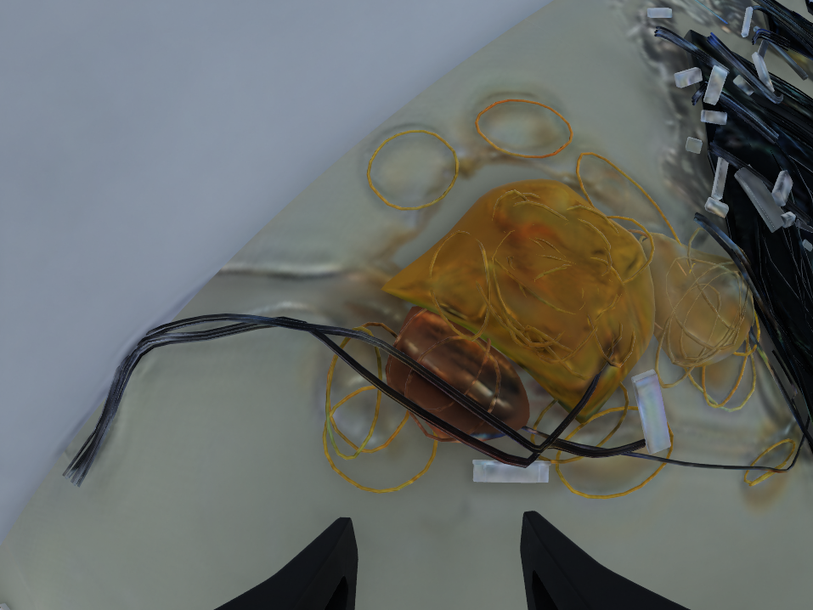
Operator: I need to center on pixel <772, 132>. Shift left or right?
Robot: right
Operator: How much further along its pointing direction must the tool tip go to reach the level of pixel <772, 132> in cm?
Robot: 9.6 cm
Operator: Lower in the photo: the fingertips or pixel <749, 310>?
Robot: the fingertips
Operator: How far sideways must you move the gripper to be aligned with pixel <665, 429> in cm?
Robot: 8.4 cm right
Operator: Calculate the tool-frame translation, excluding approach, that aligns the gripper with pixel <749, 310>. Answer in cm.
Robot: 14.0 cm right, 3.3 cm up
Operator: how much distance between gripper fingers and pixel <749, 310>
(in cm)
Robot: 16.2 cm
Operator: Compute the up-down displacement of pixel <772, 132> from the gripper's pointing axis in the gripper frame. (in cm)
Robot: 11.6 cm up
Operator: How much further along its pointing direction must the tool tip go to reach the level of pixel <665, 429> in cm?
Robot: 4.6 cm
